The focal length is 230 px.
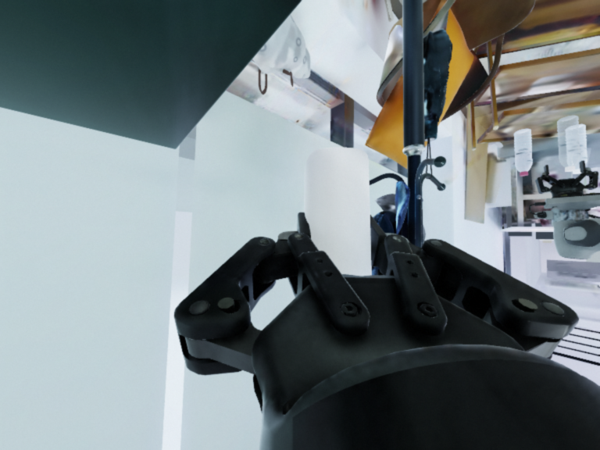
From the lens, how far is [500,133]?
3.939 feet

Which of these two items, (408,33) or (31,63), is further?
(408,33)

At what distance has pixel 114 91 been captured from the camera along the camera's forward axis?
0.258m

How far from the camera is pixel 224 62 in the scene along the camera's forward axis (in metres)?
0.211

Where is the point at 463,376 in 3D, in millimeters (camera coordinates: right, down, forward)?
(24, 22, 34)

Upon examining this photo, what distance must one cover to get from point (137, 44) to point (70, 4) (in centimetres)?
4.0

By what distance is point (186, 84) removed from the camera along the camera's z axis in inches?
9.57

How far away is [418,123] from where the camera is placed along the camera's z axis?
1.907 ft

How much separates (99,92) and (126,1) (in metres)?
0.147

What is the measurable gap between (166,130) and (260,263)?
33.8 centimetres

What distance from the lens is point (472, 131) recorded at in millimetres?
1253

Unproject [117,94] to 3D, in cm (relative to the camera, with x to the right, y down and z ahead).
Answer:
(-20.6, -14.7, 26.4)

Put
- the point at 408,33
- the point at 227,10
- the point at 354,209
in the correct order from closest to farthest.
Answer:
the point at 354,209, the point at 227,10, the point at 408,33

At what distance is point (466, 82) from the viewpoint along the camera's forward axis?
41.14 inches

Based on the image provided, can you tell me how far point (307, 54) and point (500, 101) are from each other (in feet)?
3.634

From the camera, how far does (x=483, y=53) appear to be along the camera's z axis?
129.9 centimetres

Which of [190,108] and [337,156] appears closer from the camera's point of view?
[337,156]

